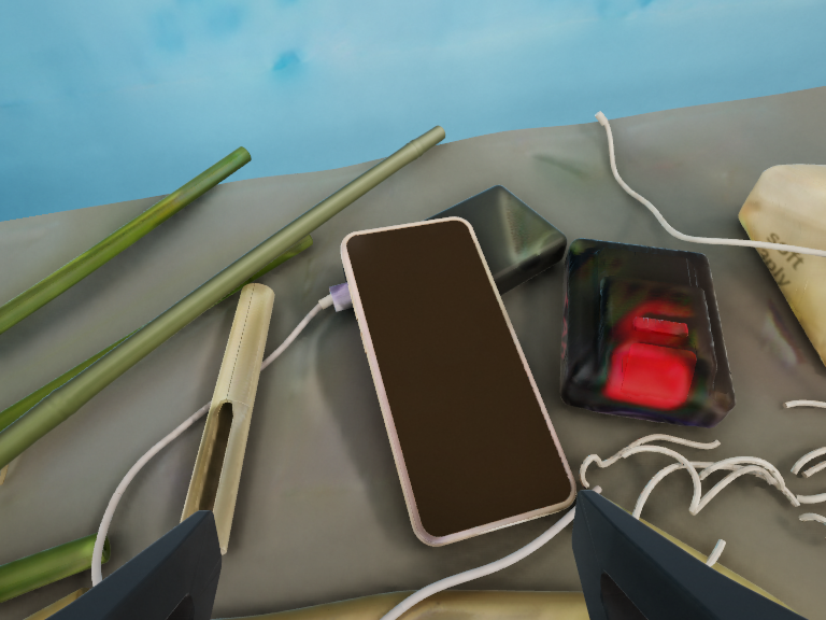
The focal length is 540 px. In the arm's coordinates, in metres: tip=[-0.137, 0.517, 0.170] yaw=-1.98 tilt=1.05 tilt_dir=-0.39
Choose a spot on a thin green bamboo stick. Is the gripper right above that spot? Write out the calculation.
Thin green bamboo stick: at (27, 428)
Where the gripper would land: below the image
Error right in the image: about -0.176 m
Error up in the image: about 0.085 m
Image right, in the arm's axes = (cos(yaw), sin(yaw)) = (cos(-1.98), sin(-1.98)) = (-0.398, -0.917)
Image up, in the arm's axes = (-sin(yaw), cos(yaw)) = (0.917, -0.398)
Move = error right * image right + error up * image up = -0.176 * (-0.398, -0.917) + 0.085 * (0.917, -0.398) = (0.148, 0.128) m
Goal = tip + move = (-0.137, 0.517) + (0.148, 0.128) = (0.011, 0.645) m
Distance to move = sqrt(0.148^2 + 0.128^2) = 0.196 m
Lined up (within 0.02 m)? 0.196 >= 0.02, so no
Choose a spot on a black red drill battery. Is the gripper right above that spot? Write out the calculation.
Black red drill battery: at (632, 352)
Where the gripper would land: below the image
Error right in the image: about 0.112 m
Error up in the image: about 0.109 m
Image right, in the arm's axes = (cos(yaw), sin(yaw)) = (cos(-1.98), sin(-1.98)) = (-0.398, -0.917)
Image up, in the arm's axes = (-sin(yaw), cos(yaw)) = (0.917, -0.398)
Move = error right * image right + error up * image up = 0.112 * (-0.398, -0.917) + 0.109 * (0.917, -0.398) = (0.055, -0.146) m
Goal = tip + move = (-0.137, 0.517) + (0.055, -0.146) = (-0.082, 0.371) m
Distance to move = sqrt(0.055^2 + (-0.146)^2) = 0.156 m
Lined up (within 0.02 m)? 0.156 >= 0.02, so no
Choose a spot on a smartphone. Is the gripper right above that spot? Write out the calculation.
Smartphone: at (504, 469)
Where the gripper would land: below the image
Error right in the image: about 0.046 m
Error up in the image: about 0.064 m
Image right, in the arm's axes = (cos(yaw), sin(yaw)) = (cos(-1.98), sin(-1.98)) = (-0.398, -0.917)
Image up, in the arm's axes = (-sin(yaw), cos(yaw)) = (0.917, -0.398)
Move = error right * image right + error up * image up = 0.046 * (-0.398, -0.917) + 0.064 * (0.917, -0.398) = (0.040, -0.068) m
Goal = tip + move = (-0.137, 0.517) + (0.040, -0.068) = (-0.097, 0.449) m
Distance to move = sqrt(0.040^2 + (-0.068)^2) = 0.079 m
Lined up (within 0.02 m)? 0.079 >= 0.02, so no
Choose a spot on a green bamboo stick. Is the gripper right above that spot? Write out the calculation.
Green bamboo stick: at (134, 230)
Where the gripper would land: below the image
Error right in the image: about -0.171 m
Error up in the image: about 0.227 m
Image right, in the arm's axes = (cos(yaw), sin(yaw)) = (cos(-1.98), sin(-1.98)) = (-0.398, -0.917)
Image up, in the arm's axes = (-sin(yaw), cos(yaw)) = (0.917, -0.398)
Move = error right * image right + error up * image up = -0.171 * (-0.398, -0.917) + 0.227 * (0.917, -0.398) = (0.276, 0.066) m
Goal = tip + move = (-0.137, 0.517) + (0.276, 0.066) = (0.139, 0.583) m
Distance to move = sqrt(0.276^2 + 0.066^2) = 0.284 m
Lined up (within 0.02 m)? 0.284 >= 0.02, so no
